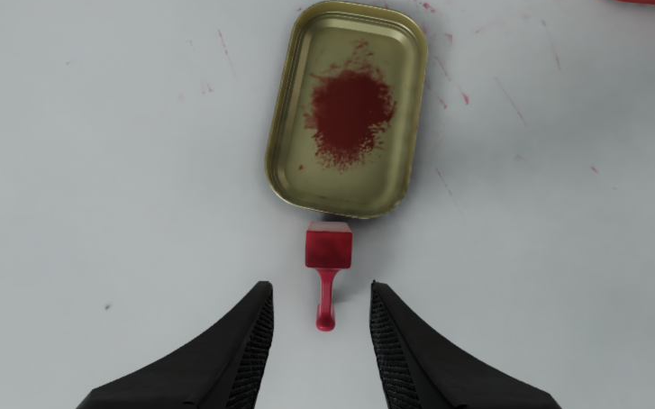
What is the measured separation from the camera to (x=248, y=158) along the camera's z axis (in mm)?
184

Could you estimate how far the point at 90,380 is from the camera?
0.165 metres

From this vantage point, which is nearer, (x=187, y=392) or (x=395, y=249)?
(x=187, y=392)

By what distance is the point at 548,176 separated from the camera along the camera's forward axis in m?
0.184

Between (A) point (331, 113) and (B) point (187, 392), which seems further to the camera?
(A) point (331, 113)

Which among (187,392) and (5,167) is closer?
(187,392)

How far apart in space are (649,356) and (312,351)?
0.196 meters

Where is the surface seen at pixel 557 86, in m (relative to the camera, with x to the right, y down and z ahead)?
(0.151, -0.078, 0.193)

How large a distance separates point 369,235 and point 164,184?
0.129 m

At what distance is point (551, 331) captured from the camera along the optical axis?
17.1 cm

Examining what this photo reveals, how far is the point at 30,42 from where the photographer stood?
19.3cm

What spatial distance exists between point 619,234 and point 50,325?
0.341m

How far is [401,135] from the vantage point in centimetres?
18.3

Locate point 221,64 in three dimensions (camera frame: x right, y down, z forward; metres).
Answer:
(-0.069, -0.091, 0.192)

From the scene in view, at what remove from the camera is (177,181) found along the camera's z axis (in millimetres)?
181

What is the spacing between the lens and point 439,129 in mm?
188

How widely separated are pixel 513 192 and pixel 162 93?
0.230 metres
